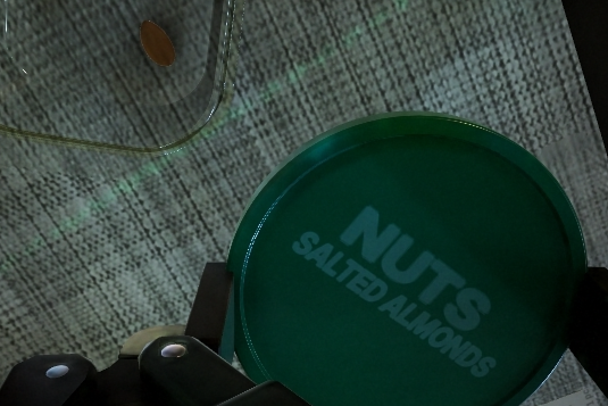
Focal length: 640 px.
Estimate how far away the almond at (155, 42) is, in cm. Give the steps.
True span ≈ 1.6 cm
Opposite edges: (142, 22), (170, 64)
Span in the image = sqrt((170 - 142)^2 + (64 - 22)^2) = 50 px
Depth = focal length * true span / span in the image = 640 * 1.6 / 50 = 20.5 cm
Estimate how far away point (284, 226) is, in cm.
14.6
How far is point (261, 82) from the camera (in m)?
0.223
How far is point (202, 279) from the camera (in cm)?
14.4
